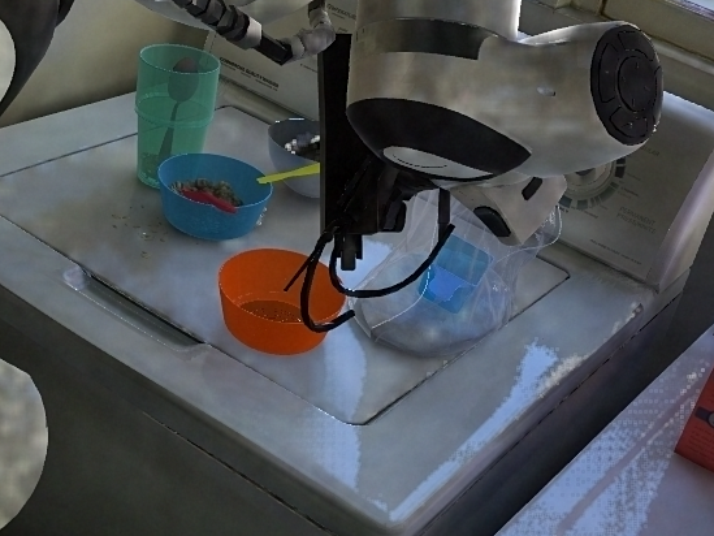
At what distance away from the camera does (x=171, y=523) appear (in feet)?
3.51

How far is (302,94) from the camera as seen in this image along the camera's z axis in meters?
1.54

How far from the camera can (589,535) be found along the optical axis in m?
0.97

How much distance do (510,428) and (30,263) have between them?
1.567 ft

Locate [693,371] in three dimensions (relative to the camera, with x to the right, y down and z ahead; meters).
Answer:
(0.346, 0.106, 1.223)

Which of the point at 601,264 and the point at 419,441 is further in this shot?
the point at 601,264

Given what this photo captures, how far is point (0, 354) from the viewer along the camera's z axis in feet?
3.72

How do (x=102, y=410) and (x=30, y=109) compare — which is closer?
(x=102, y=410)

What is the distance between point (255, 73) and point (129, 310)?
1.778 ft

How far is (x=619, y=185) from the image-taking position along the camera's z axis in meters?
1.35

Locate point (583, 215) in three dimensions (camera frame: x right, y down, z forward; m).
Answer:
(0.259, -0.060, 1.368)

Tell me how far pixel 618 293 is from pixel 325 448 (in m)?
0.48

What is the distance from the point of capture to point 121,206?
125.1 cm

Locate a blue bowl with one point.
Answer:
(212,224)

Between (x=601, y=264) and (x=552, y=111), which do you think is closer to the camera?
(x=552, y=111)

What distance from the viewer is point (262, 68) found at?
5.128 feet

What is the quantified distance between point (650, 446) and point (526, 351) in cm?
16.0

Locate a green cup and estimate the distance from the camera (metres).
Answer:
(177, 98), 1.234 metres

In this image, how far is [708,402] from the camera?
106.2cm
